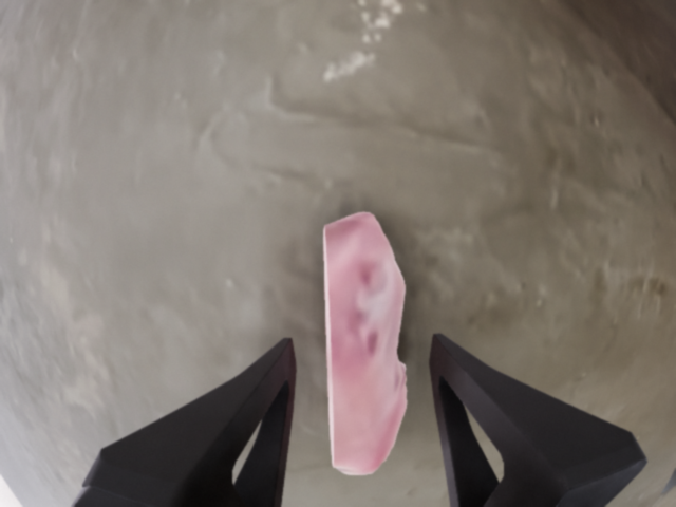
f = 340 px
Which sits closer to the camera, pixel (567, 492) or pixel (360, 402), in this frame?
pixel (567, 492)
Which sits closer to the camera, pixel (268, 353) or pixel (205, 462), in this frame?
pixel (205, 462)
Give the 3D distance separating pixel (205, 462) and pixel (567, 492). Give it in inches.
2.2
